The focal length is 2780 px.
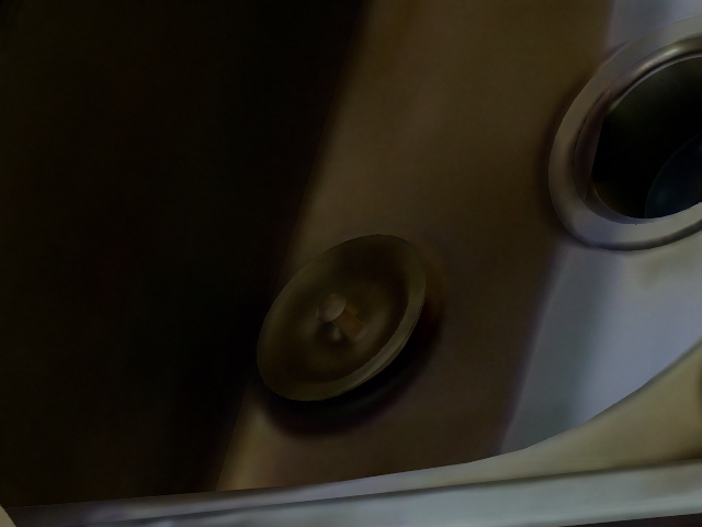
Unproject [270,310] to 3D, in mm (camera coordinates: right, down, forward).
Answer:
(-32, 19, 1118)

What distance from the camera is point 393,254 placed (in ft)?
3.593

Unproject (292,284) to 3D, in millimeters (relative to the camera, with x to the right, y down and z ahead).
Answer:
(-24, 9, 1119)

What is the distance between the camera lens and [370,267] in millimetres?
1107

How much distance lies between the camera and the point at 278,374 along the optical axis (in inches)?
42.94

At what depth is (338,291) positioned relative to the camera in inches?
43.88

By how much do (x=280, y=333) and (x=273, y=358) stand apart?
0.56 inches

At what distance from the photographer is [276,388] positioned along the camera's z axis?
1.086m

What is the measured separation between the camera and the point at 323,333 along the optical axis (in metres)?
1.104

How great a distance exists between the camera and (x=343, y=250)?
1113 millimetres

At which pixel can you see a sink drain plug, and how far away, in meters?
[364, 284], 1.108 meters

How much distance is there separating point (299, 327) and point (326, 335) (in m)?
0.014

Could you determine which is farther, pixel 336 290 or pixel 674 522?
pixel 336 290

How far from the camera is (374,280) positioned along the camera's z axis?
1.106m

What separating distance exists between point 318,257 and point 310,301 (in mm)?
18

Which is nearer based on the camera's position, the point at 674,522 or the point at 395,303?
the point at 674,522

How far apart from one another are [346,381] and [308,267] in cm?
7.2
